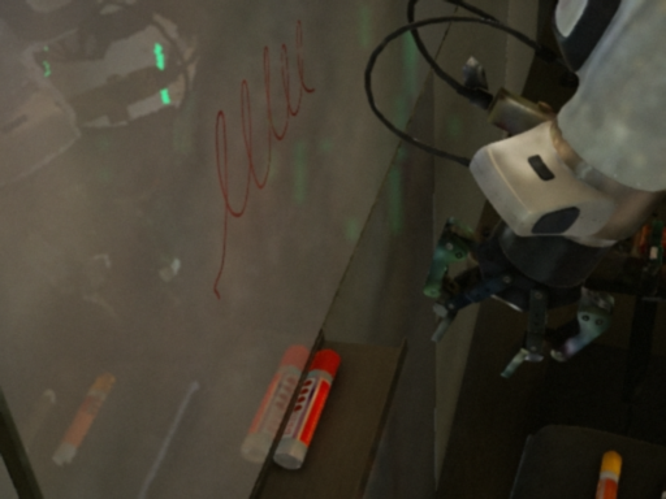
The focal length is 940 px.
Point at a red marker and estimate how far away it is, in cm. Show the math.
Location: (316, 391)
Edge pixels: (291, 413), (315, 423)
Apparent size = sqrt((315 - 291)^2 + (423 - 413)^2) = 26 px
Physical size: about 2.2 cm
Depth = focal length * physical size / apparent size = 940 * 2.2 / 26 = 79.5 cm
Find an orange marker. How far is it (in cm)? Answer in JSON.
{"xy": [604, 486], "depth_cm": 87.0}
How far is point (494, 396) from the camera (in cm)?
201.5
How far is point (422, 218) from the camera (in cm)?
132.6
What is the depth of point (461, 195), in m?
1.713
